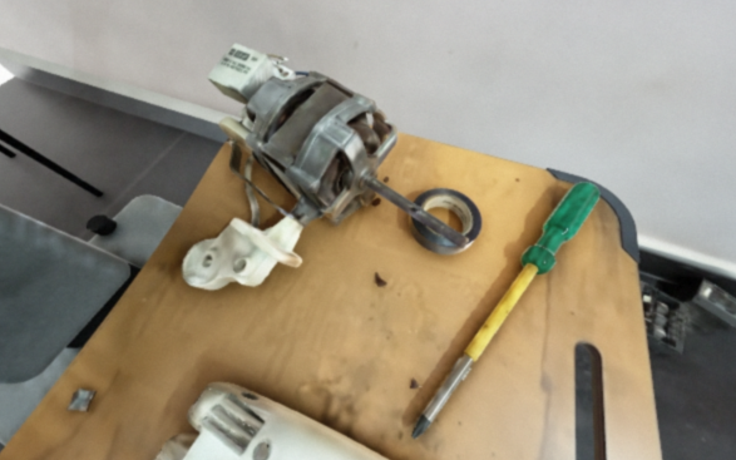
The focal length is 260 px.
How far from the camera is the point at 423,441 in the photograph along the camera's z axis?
160mm

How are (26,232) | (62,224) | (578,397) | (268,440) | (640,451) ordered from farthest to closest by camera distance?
1. (62,224)
2. (578,397)
3. (26,232)
4. (640,451)
5. (268,440)

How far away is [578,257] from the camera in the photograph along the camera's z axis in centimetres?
21.4

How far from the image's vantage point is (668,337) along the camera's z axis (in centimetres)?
62.1

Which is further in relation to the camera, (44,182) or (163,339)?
(44,182)

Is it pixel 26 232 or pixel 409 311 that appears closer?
pixel 409 311

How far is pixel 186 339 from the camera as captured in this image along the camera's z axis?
0.622 feet

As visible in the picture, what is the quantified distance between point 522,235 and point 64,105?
1.66 meters

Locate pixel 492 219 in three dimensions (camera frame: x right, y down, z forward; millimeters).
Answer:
(112, -9, 231)

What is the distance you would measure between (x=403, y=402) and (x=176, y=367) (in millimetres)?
153

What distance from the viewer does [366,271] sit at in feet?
0.69

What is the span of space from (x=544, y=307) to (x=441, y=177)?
13.9 cm

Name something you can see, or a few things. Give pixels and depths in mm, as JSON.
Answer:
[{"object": "small silver hardware", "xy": [78, 397], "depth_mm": 172}, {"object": "green handled screwdriver", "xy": [587, 196], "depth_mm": 213}, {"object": "grey motor", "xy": [295, 115], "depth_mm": 180}]

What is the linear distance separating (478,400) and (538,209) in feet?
0.55

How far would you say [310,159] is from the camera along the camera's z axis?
0.539 feet

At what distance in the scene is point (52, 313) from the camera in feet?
1.07

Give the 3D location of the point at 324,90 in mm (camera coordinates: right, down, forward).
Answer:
(-30, -97, 183)

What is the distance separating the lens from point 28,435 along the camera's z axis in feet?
0.55
